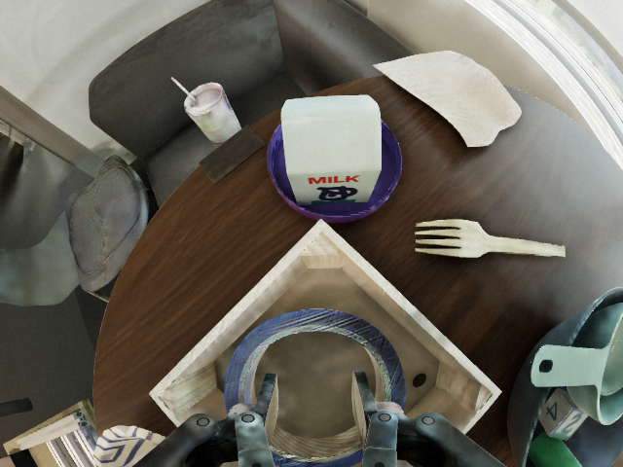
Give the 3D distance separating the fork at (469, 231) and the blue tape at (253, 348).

Around 6.2 in.

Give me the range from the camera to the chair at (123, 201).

Around 36.5 in.

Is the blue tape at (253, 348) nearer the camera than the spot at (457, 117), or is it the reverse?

The blue tape at (253, 348).

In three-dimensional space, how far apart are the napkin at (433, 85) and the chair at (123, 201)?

Around 44.6 in.

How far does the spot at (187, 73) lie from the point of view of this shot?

Around 32.1 in.

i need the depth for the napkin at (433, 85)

Around 8.2 in.

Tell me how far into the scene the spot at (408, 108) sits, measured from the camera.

Around 8.2 in.

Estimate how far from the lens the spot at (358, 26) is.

Around 25.0 in.

